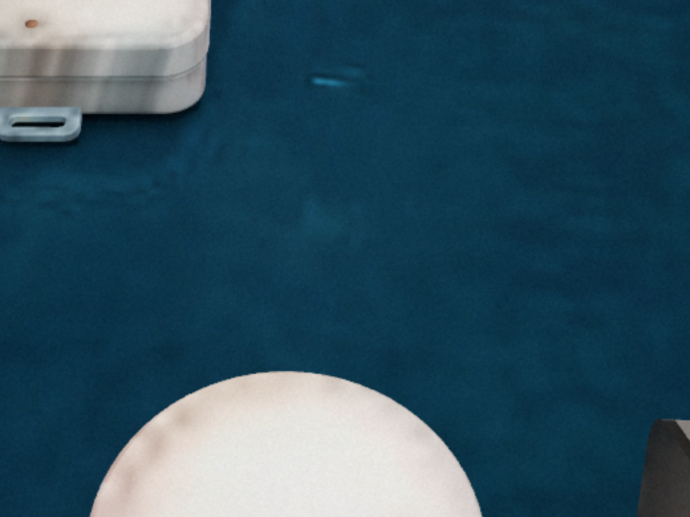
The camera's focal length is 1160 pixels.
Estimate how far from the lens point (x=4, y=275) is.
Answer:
About 28.8 cm from the camera.
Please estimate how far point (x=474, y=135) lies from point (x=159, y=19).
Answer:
My estimate is 9.3 cm.
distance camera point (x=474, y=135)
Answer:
Maybe 32.8 cm.
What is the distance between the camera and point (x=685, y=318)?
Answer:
I'd say 29.0 cm.
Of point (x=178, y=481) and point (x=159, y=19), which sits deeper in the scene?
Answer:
Point (x=159, y=19), I'd say.
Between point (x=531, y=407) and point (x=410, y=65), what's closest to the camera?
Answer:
Point (x=531, y=407), it seems.
